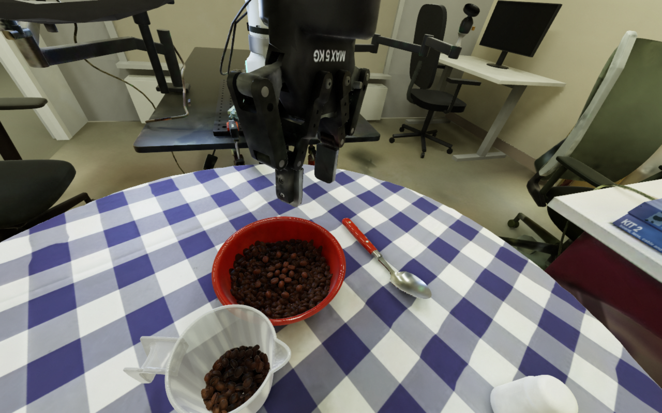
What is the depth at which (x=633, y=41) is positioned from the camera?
89.8 centimetres

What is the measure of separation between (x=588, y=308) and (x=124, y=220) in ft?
3.266

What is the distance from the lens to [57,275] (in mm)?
316

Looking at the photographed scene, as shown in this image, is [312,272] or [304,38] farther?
[312,272]

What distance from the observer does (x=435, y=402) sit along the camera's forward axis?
0.255m

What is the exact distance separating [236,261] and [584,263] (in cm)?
76.9

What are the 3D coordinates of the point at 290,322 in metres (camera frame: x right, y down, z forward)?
(-0.041, 0.120, 0.248)

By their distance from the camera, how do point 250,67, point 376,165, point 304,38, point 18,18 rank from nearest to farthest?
point 18,18 → point 304,38 → point 250,67 → point 376,165

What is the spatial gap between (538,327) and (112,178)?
2184 millimetres

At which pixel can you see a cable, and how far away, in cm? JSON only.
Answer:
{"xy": [185, 109], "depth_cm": 61.5}

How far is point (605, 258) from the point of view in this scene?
1.745 ft

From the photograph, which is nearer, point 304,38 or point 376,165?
point 304,38

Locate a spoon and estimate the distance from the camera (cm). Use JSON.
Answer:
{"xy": [398, 278], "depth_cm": 36.6}

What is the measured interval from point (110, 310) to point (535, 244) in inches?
68.10

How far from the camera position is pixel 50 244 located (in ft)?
1.150

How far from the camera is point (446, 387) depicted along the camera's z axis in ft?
0.872

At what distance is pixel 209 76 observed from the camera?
0.961 meters

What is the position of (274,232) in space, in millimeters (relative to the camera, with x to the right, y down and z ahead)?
(-86, 40, 368)

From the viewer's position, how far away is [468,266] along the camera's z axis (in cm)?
40.0

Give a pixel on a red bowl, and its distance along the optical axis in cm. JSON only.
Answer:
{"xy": [222, 262], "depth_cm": 30.0}
